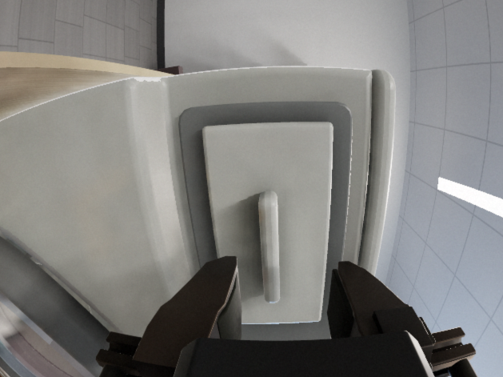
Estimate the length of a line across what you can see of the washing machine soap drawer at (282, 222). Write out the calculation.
Real size ≈ 4.8 cm
Edge pixels: (212, 224), (329, 221)
Size in pixels = √((329 − 212)² + (224 − 221)²) = 117 px
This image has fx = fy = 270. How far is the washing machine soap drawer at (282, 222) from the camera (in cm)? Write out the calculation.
Distance from the camera = focal length × real size / size in pixels = 270 × 4.8 / 117 = 11.1 cm
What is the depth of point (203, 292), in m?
0.068
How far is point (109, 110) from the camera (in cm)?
8.0
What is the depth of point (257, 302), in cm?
12.5
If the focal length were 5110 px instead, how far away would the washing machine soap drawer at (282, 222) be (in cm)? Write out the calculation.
Distance from the camera = focal length × real size / size in pixels = 5110 × 4.8 / 117 = 209.6 cm
